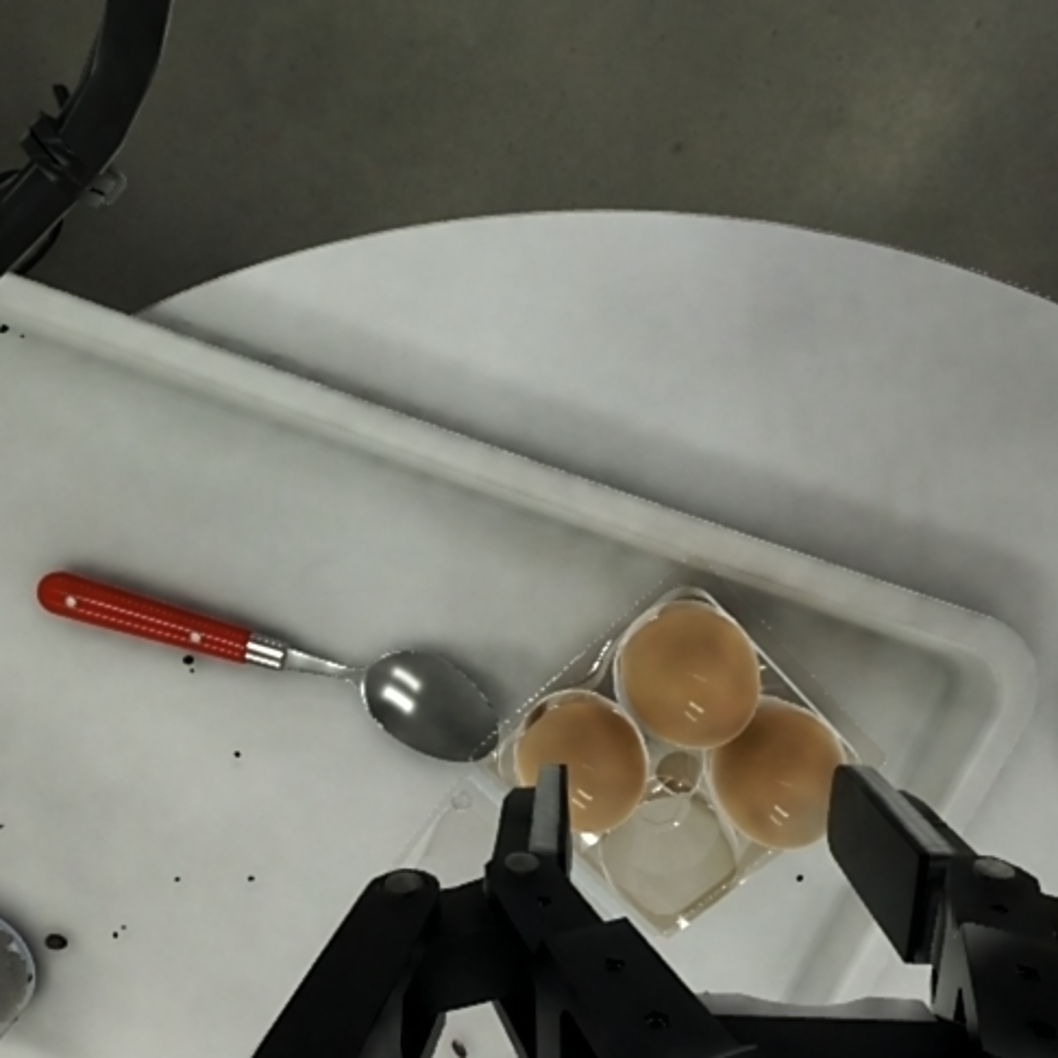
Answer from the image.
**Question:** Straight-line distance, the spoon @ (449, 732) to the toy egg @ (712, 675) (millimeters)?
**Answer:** 112

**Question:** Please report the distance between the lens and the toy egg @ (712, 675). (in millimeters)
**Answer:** 216

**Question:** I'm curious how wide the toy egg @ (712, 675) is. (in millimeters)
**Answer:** 44

